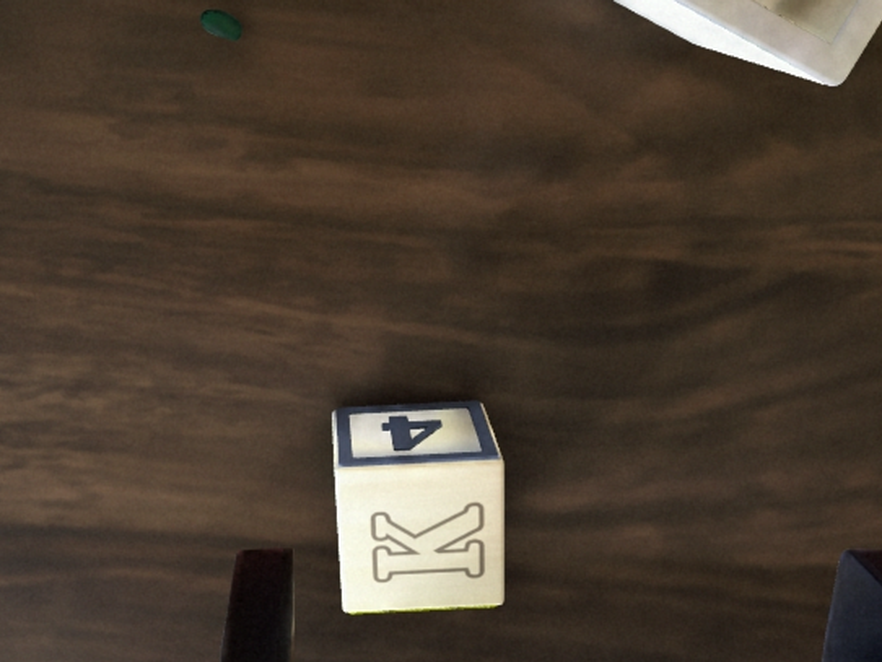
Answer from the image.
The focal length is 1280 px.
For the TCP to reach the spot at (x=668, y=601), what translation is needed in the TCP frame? 43 mm to the right, 43 mm down, 86 mm forward
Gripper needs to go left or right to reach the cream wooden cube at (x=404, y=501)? Left
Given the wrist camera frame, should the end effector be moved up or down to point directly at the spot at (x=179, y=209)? Up
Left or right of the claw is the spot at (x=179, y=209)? Left
